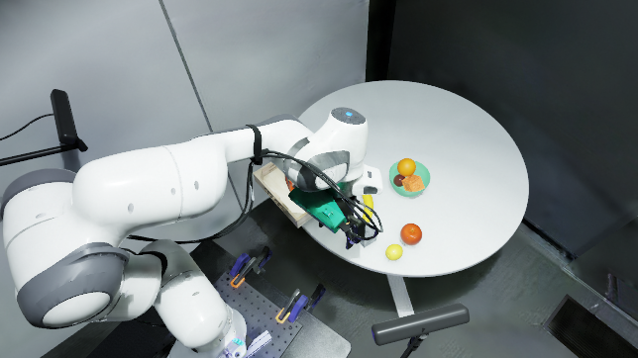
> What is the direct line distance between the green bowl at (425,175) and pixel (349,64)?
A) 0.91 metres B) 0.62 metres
A)
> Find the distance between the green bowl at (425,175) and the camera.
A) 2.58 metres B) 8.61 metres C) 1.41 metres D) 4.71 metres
C)
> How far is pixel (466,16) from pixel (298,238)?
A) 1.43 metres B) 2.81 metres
A)
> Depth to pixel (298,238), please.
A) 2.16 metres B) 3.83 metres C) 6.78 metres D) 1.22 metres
A)
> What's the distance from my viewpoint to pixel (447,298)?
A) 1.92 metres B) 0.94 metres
A)
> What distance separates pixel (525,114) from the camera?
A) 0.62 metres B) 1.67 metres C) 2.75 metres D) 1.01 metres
B)
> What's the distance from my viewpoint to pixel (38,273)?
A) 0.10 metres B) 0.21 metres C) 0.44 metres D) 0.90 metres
C)
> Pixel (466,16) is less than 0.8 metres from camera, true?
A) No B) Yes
A)
